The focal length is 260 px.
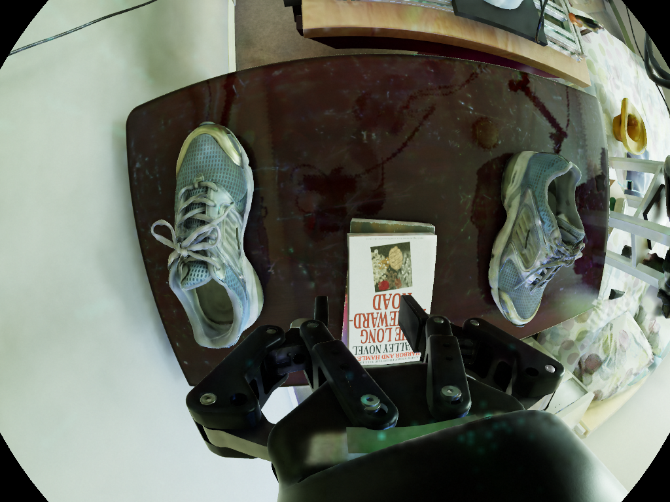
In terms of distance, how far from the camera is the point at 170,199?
1.019 feet

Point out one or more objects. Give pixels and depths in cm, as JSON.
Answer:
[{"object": "blue grey trainer", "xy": [219, 268], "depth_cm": 22.9}, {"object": "thick book", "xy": [362, 226], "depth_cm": 30.4}]

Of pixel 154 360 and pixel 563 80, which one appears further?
pixel 563 80

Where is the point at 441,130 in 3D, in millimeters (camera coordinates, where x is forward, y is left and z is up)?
(306, -143, 161)

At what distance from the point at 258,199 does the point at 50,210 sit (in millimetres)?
283

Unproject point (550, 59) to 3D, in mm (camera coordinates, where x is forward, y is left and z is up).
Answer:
(280, -411, 366)

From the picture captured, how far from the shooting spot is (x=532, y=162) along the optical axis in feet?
0.873

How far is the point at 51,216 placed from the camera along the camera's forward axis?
18.0cm

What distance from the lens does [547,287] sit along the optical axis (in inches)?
14.77

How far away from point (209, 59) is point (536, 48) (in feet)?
3.014

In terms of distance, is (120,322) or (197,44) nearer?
(120,322)

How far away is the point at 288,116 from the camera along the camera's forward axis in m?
0.295

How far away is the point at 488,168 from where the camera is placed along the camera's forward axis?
0.320 meters

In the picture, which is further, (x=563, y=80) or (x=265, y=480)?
(x=563, y=80)

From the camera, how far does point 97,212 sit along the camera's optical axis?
0.268 meters

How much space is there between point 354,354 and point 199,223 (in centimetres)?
24.7

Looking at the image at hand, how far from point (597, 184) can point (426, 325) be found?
0.564 meters

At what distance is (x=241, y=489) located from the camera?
471 millimetres
